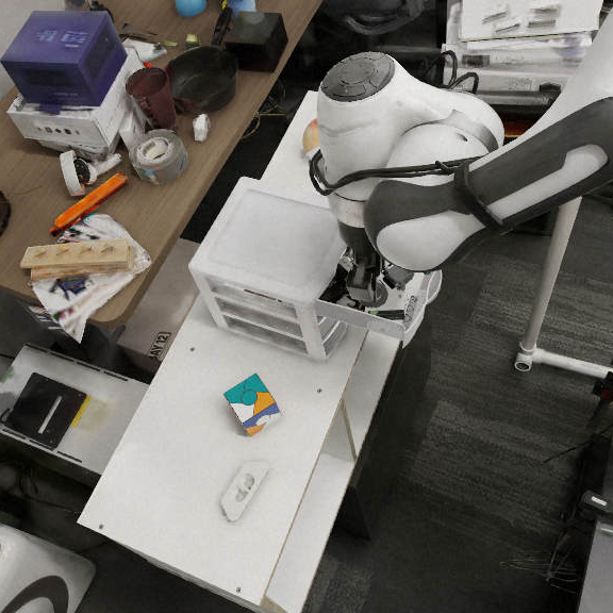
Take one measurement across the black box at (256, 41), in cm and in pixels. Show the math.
Actual size ≈ 15.1 cm
Endpoints: (224, 39), (287, 43)
Size in the image = √((287 − 224)² + (43 − 39)²) = 63 px
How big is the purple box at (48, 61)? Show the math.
Actual size ≈ 23.9 cm
Endpoints: (0, 61), (124, 61)
Size in the image = 124 − 0 = 124 px
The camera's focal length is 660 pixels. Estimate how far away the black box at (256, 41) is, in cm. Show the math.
Depth = focal length × actual size / size in the image = 660 × 15.1 / 63 = 158.2 cm
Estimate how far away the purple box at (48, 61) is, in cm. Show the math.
Depth = focal length × actual size / size in the image = 660 × 23.9 / 124 = 127.2 cm
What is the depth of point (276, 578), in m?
1.16
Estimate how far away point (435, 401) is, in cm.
178.9
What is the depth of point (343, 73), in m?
0.61
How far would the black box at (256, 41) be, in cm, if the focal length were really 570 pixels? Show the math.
Depth = focal length × actual size / size in the image = 570 × 15.1 / 63 = 136.6 cm
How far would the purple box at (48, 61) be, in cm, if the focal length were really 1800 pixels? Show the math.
Depth = focal length × actual size / size in the image = 1800 × 23.9 / 124 = 346.9 cm
